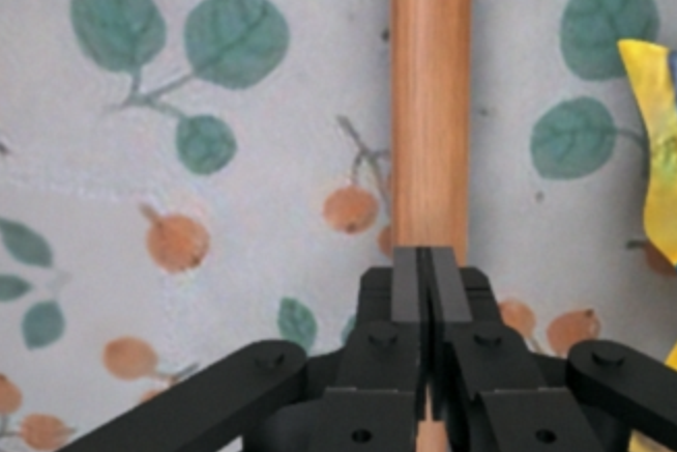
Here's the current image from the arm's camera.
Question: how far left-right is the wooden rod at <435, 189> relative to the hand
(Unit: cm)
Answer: 0.8 to the right

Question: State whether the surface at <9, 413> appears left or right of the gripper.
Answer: left

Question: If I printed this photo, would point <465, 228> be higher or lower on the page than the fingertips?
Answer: higher

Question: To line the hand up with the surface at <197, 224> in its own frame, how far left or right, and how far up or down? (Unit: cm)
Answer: 8.2 to the left and 2.4 down

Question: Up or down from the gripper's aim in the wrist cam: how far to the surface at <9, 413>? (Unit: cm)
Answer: 11.6 down

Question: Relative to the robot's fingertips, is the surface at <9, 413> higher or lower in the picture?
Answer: lower

